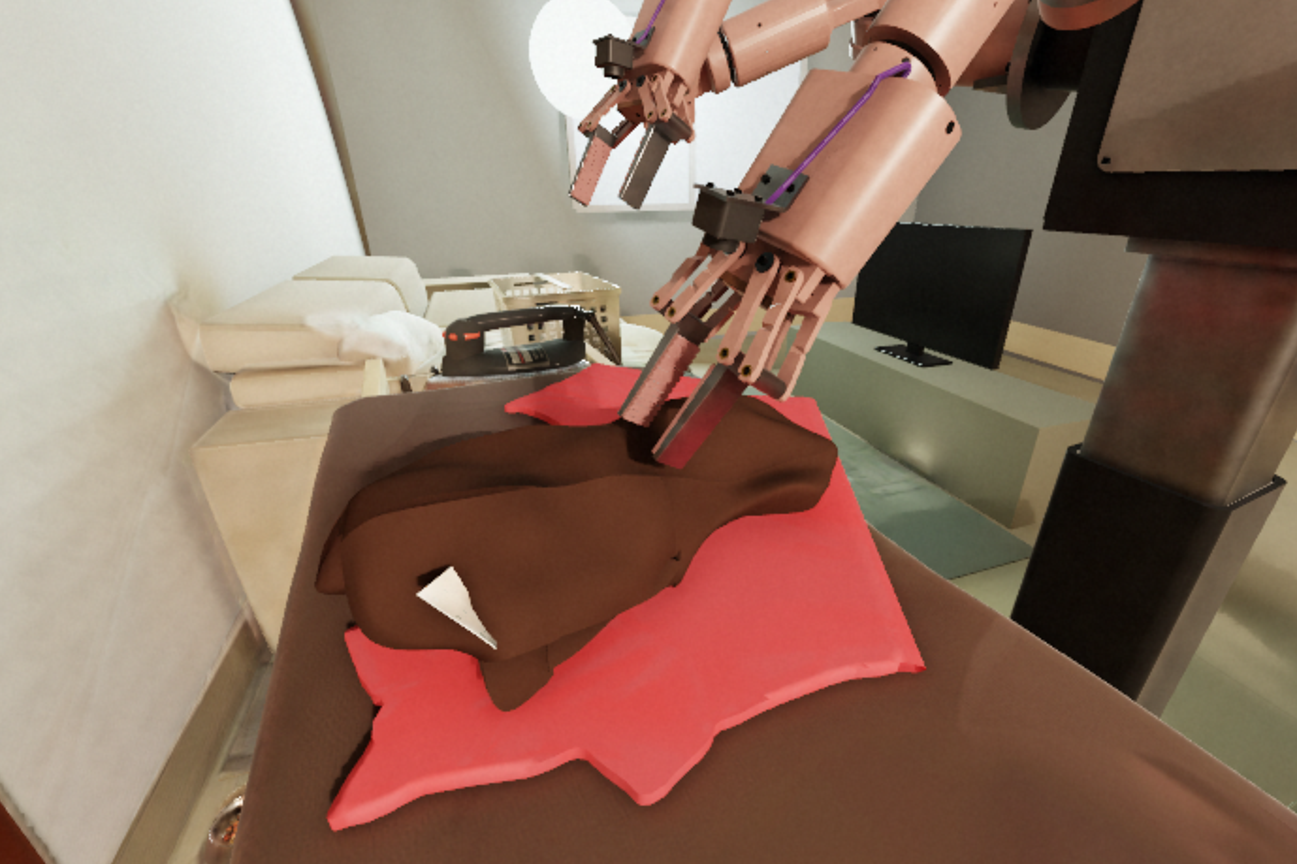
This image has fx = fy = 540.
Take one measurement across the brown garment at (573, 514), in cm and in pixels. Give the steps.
Physical span ≈ 12.1 cm
Opposite edges: (515, 427), (635, 605)
Apparent span = √((635 − 515)² + (605 − 427)²) = 215 px
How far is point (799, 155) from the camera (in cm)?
25.5
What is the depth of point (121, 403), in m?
1.06
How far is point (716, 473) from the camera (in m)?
0.34
